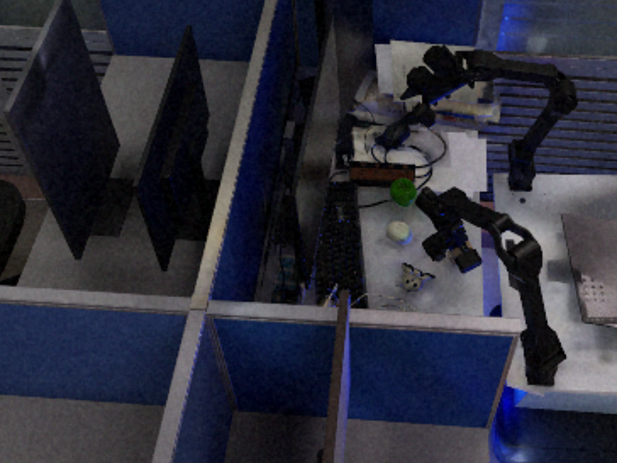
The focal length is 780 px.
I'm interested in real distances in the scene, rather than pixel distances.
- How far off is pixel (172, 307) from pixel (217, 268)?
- 0.13 m
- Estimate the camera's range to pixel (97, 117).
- 2.17 m
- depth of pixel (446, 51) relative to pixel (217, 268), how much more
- 0.26 m
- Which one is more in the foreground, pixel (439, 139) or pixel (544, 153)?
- Pixel (439, 139)
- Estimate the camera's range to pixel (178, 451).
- 1.41 m
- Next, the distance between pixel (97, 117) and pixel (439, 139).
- 1.01 m
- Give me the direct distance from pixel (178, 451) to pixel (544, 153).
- 1.95 m
